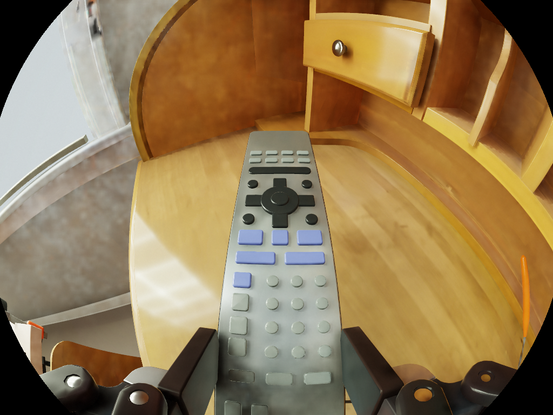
Give the depth of the remote control near <291, 274> relative to the camera. (Unit: cm)
around 8.5 cm
Tell me the distance from the camera to the spot at pixel <224, 328>. (Unit: cm)
around 6.9 cm
The spot at pixel <244, 37> — depth, in cm?
around 27.9 cm
Judge whether the spot at pixel <231, 174> lies more than 50 cm away from the camera.
no
What distance separates the spot at pixel <211, 232> from the camera, in cm?
around 24.3 cm
Depth of the spot at pixel <423, 266> from the viewer, in cm?
around 19.8 cm
What's the length of the vector from the spot at pixel <231, 287> to the remote control near <291, 274>, in cm?
around 2.7 cm
